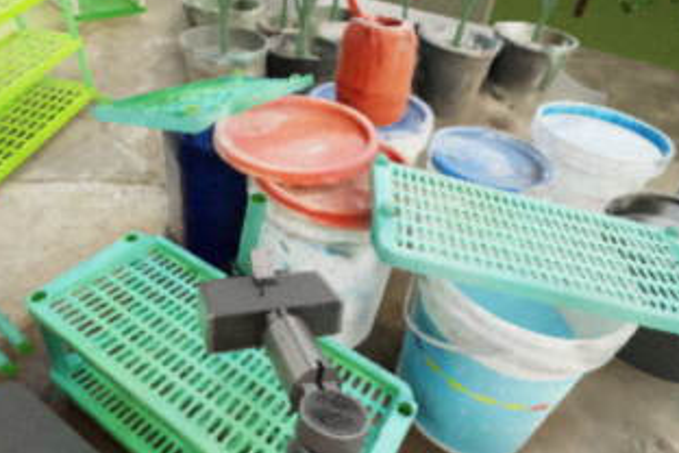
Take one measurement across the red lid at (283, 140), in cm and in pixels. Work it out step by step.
Actual size ≈ 30.4 cm
Edges: (213, 140), (378, 140)
Size in the image = 378 - 213 = 165 px
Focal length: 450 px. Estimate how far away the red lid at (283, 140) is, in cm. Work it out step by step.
Depth = focal length · actual size / size in the image = 450 · 30.4 / 165 = 82.9 cm
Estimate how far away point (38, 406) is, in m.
0.740
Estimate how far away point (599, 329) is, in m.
0.711
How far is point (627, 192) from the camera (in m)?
1.113
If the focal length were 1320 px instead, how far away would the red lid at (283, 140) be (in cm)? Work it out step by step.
Depth = focal length · actual size / size in the image = 1320 · 30.4 / 165 = 243.2 cm
